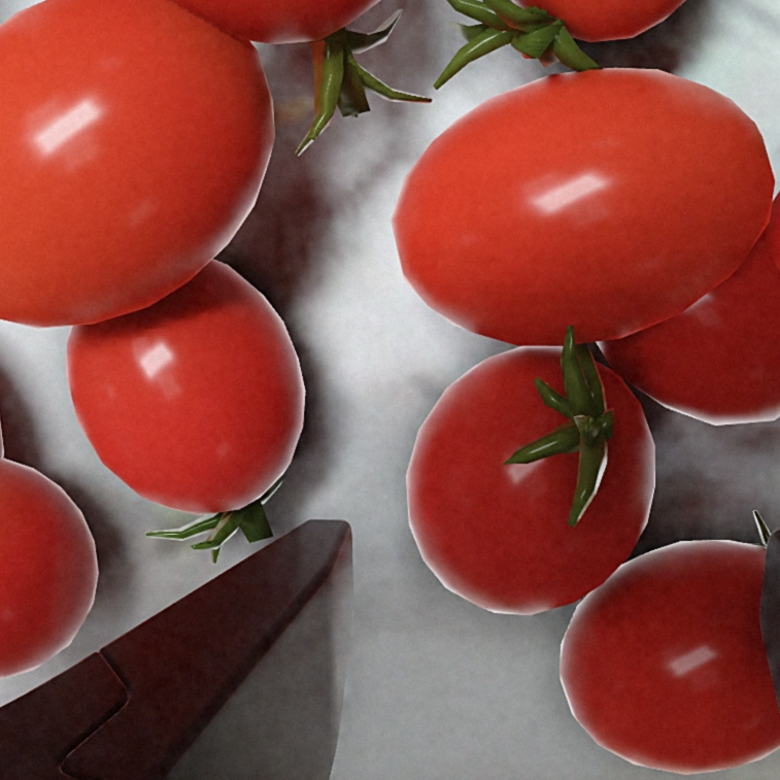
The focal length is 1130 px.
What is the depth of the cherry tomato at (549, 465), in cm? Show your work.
Real span ≈ 2.8 cm
Edges: (426, 564), (635, 397)
Span in pixels = √((635 − 426)² + (564 − 397)²) = 268 px
Depth = focal length × real span ÷ span in pixels = 1130 × 2.8 ÷ 268 = 11.8 cm
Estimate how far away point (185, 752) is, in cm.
6.2
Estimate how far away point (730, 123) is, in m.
0.103
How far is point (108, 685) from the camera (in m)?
0.069
